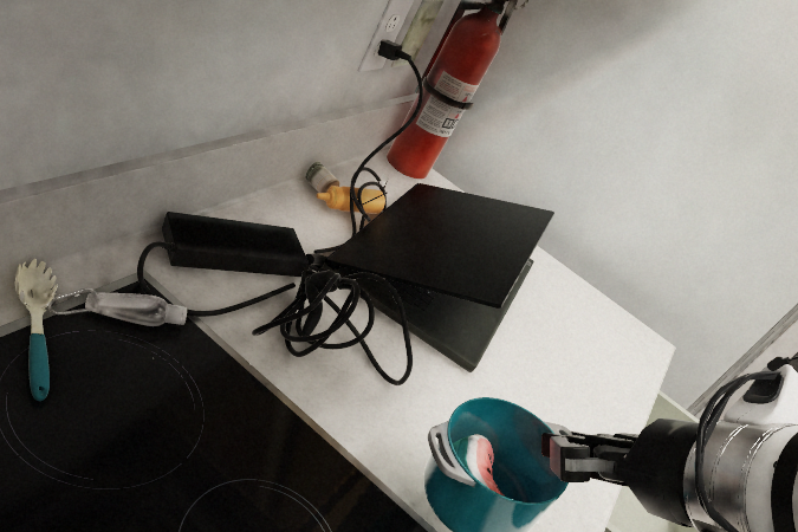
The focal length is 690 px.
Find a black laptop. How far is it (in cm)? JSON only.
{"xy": [473, 261], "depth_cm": 91.6}
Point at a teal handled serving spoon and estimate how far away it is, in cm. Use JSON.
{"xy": [43, 281], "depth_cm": 68.3}
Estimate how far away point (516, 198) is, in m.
1.297
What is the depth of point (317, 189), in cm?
104.1
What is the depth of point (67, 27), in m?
0.559
